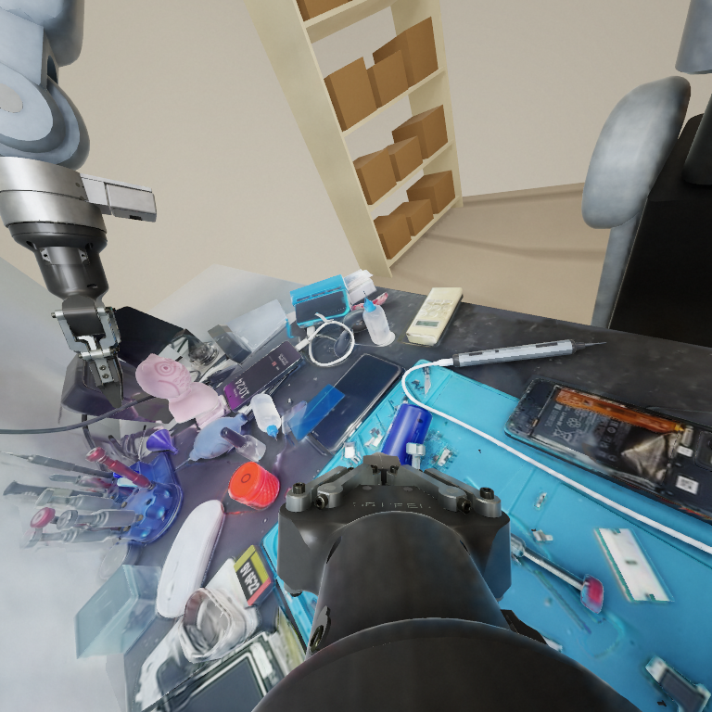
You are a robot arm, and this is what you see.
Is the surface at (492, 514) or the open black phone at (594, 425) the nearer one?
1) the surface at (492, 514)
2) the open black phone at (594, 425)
1)
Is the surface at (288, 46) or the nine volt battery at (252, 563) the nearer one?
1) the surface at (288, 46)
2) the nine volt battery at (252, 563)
2)
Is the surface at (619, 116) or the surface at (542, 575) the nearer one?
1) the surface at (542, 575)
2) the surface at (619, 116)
1)
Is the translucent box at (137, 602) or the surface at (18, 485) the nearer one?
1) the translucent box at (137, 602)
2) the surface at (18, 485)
1)
